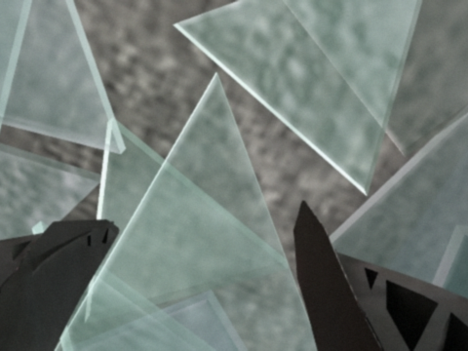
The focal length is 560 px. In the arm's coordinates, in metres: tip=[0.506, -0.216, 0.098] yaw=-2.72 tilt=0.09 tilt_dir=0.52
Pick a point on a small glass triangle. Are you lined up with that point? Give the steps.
Small glass triangle: at (338, 51)
Spot straight below the gripper: (206, 212)
Error right in the image ≈ 0.026 m
Error up in the image ≈ 0.040 m
Image right, in the arm's axes = (cos(yaw), sin(yaw)) = (cos(-2.72), sin(-2.72)) = (-0.912, -0.409)
Image up, in the arm's axes = (-sin(yaw), cos(yaw)) = (0.409, -0.912)
Move = error right · image right + error up · image up = 0.026 · (-0.912, -0.409) + 0.040 · (0.409, -0.912) = (-0.007, -0.047) m
Target = tip + move = (0.506, -0.216) + (-0.007, -0.047) = (0.499, -0.263) m
Length of the move = √((-0.007)² + (-0.047)²) = 0.048 m
Lined up (within 0.02 m)? 0.048 ≥ 0.02, so no
